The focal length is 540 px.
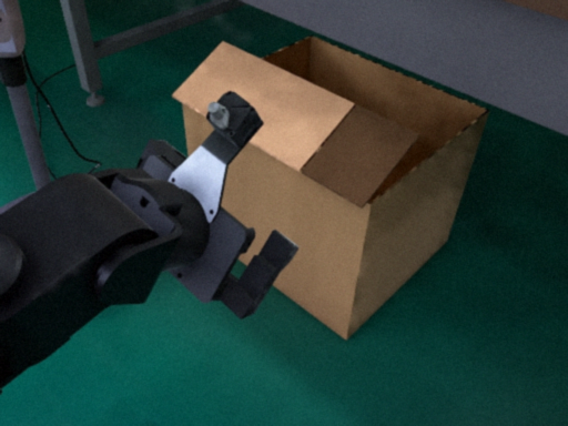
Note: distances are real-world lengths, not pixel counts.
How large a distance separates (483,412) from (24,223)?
957mm

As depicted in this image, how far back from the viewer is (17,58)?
94.2cm

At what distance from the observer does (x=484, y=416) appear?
39.70 inches

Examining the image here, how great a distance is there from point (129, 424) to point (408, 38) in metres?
0.798

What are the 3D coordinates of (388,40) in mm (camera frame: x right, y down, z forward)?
(137, -225, 708)

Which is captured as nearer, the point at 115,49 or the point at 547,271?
the point at 547,271

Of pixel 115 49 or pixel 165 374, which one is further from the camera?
pixel 115 49

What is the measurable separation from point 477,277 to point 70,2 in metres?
1.312

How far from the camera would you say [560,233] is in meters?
1.379

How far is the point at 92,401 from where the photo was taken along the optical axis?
3.310 feet

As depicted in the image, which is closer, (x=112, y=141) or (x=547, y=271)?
(x=547, y=271)

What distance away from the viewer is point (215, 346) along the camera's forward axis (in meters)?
1.103

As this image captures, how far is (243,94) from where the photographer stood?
102.7 cm

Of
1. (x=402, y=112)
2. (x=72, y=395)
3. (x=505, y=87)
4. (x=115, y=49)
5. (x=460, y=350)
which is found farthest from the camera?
(x=115, y=49)

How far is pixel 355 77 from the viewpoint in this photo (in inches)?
50.72

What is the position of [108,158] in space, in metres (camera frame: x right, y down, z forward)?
(-0.504, -0.157, 1.556)

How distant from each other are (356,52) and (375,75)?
0.902 m

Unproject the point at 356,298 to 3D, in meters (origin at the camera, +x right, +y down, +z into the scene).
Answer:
(0.140, 0.165, 1.044)

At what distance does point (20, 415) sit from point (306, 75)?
0.981m

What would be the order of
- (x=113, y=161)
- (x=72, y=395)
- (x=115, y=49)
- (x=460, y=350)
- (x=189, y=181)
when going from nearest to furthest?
(x=189, y=181) < (x=72, y=395) < (x=460, y=350) < (x=113, y=161) < (x=115, y=49)

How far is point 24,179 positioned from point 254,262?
1288 mm

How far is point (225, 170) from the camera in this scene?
36.9 cm

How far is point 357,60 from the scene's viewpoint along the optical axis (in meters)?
1.260
